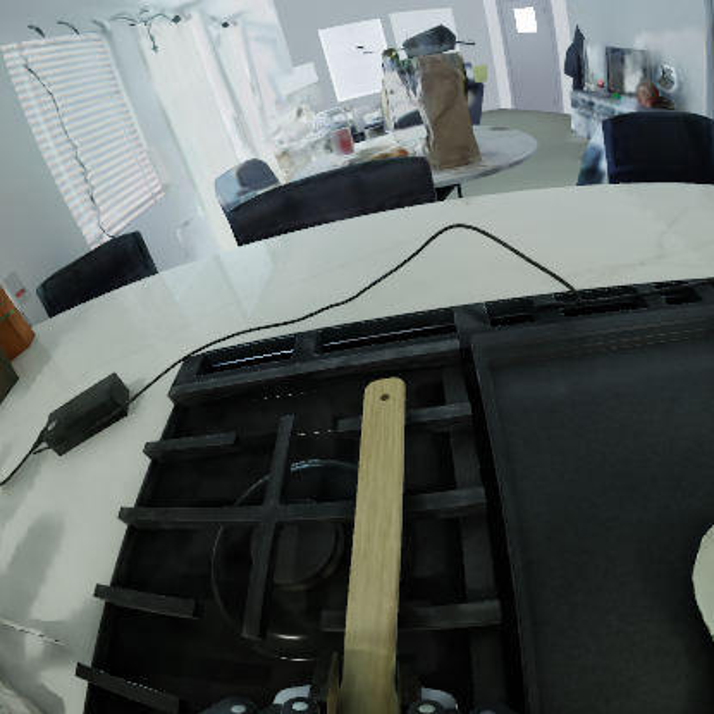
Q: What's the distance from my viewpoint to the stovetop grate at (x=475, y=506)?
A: around 19.4 centimeters
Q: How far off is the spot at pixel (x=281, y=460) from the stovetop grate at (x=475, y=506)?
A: around 12.2 centimeters
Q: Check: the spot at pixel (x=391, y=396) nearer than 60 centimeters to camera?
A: yes
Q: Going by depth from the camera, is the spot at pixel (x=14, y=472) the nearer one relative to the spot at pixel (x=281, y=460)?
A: no
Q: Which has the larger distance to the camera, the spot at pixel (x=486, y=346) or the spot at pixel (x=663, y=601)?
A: the spot at pixel (x=486, y=346)
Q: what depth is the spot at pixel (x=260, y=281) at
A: around 52.4 centimeters
